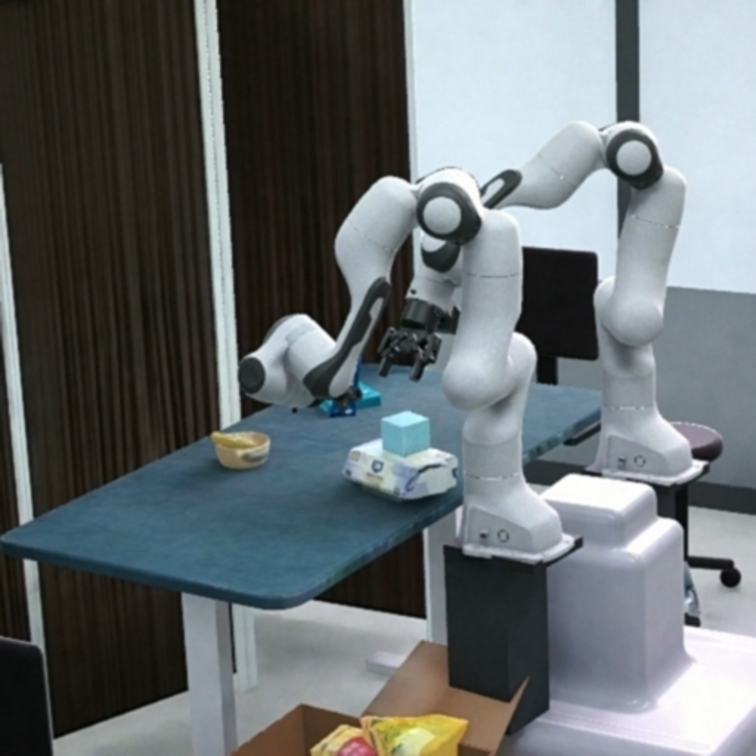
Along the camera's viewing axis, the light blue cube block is 4.24 meters out.
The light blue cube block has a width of 0.10 meters.
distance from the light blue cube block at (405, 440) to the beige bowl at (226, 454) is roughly 0.44 meters
